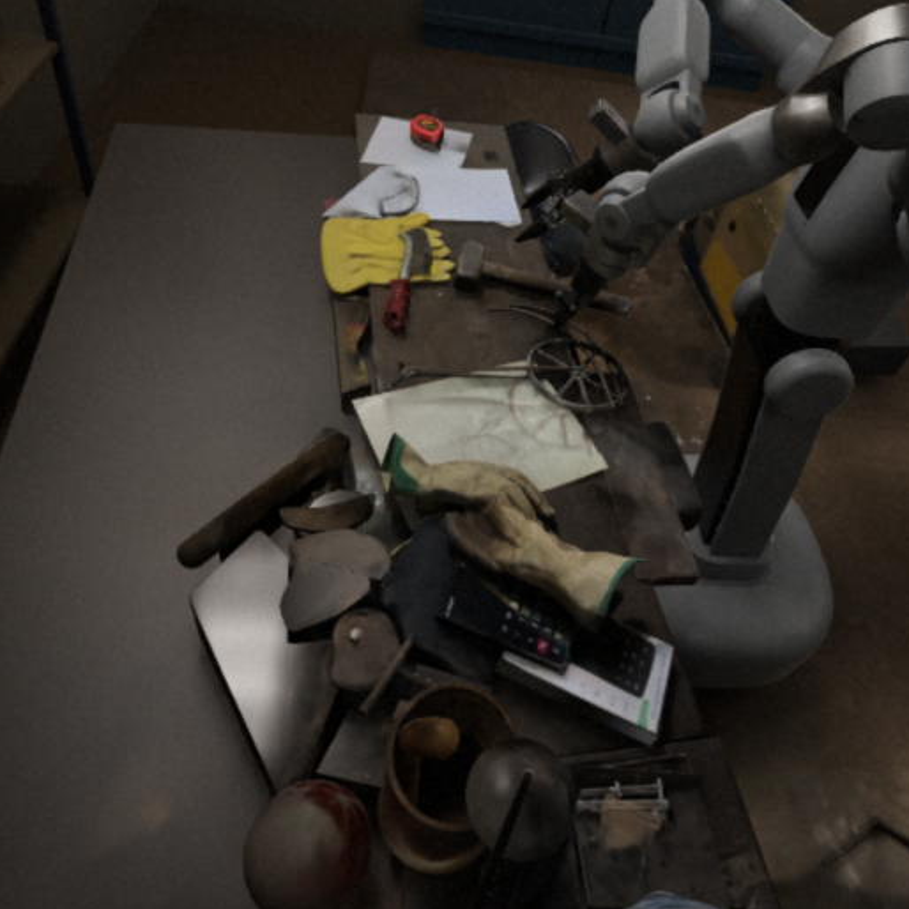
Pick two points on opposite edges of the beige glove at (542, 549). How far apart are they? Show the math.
True size ≈ 21.6 cm
Endpoints: (465, 504), (624, 598)
Size in the image = √((624 − 465)² + (598 − 504)²) = 185 px
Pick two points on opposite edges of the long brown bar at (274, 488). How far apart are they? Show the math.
True size ≈ 25.7 cm
Endpoints: (180, 562), (346, 434)
Size in the image = √((346 − 180)² + (562 − 434)²) = 210 px
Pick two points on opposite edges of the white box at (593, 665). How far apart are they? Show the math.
True size ≈ 11.2 cm
Endpoints: (573, 708), (616, 620)
Size in the image = √((616 − 573)² + (708 − 620)²) = 98 px
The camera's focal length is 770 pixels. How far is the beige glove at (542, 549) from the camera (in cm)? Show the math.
Depth = focal length × true size / size in the image = 770 × 21.6 / 185 = 89.9 cm
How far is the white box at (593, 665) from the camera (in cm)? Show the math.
Depth = focal length × true size / size in the image = 770 × 11.2 / 98 = 88.0 cm
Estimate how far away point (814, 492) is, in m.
2.344
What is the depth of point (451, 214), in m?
1.464
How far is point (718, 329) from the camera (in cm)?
284.1
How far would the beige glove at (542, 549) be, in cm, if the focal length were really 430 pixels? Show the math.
Depth = focal length × true size / size in the image = 430 × 21.6 / 185 = 50.2 cm
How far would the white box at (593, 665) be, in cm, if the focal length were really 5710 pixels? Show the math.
Depth = focal length × true size / size in the image = 5710 × 11.2 / 98 = 652.6 cm
